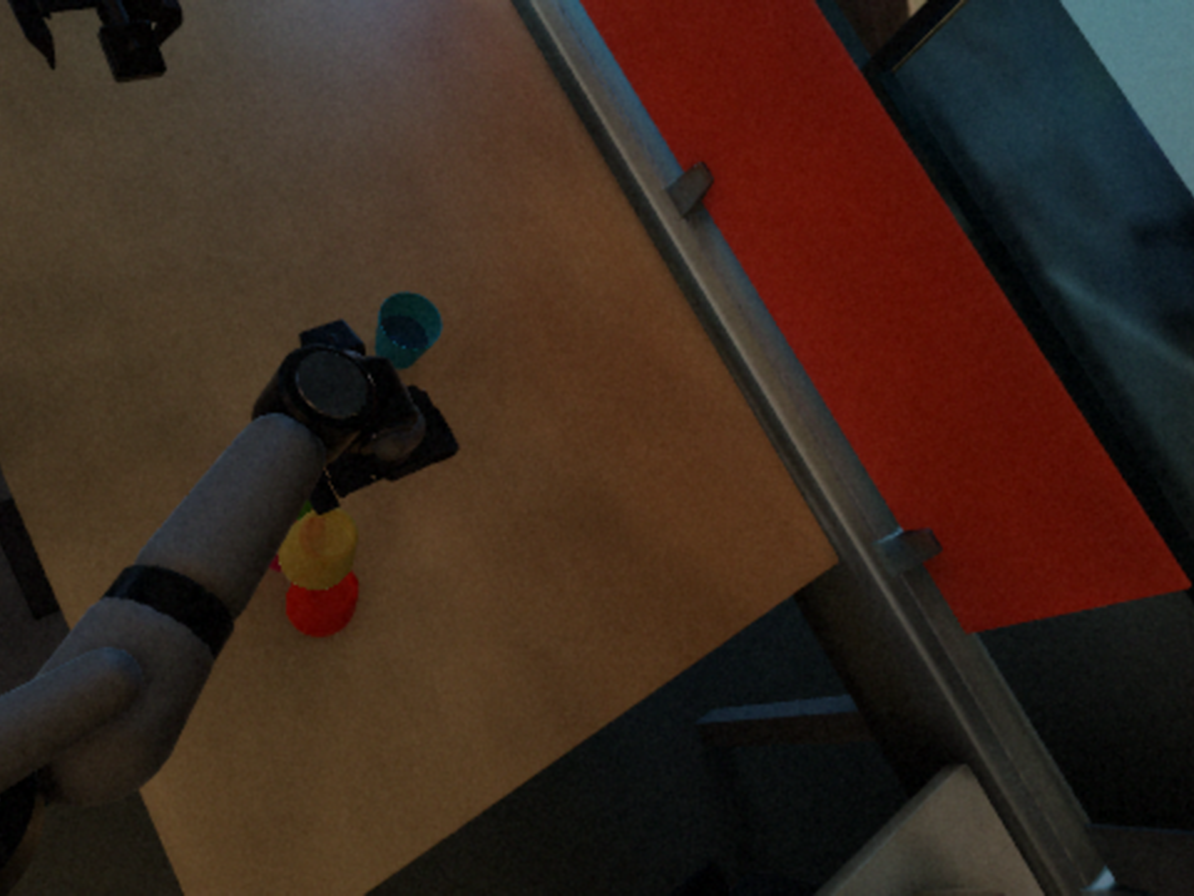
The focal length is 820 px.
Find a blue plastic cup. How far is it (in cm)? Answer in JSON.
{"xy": [406, 312], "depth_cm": 103.4}
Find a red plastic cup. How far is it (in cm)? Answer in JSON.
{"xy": [312, 620], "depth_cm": 86.2}
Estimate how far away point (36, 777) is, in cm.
34.3
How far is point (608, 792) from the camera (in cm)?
173.2
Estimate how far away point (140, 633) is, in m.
0.384
